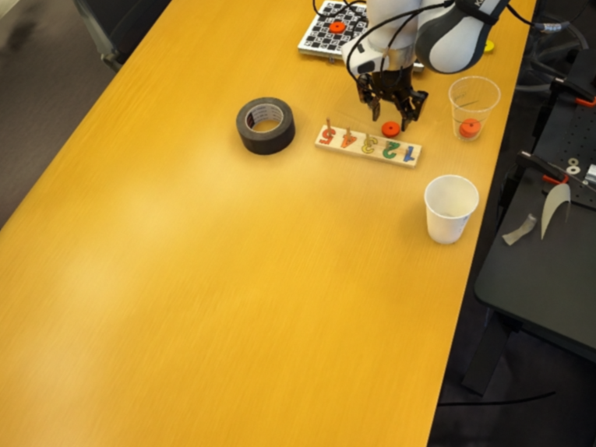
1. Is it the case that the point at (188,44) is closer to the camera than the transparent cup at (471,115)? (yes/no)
no
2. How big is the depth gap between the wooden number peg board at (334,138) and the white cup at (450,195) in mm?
166 mm
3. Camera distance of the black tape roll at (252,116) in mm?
1154 mm
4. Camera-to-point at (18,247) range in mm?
1087 mm
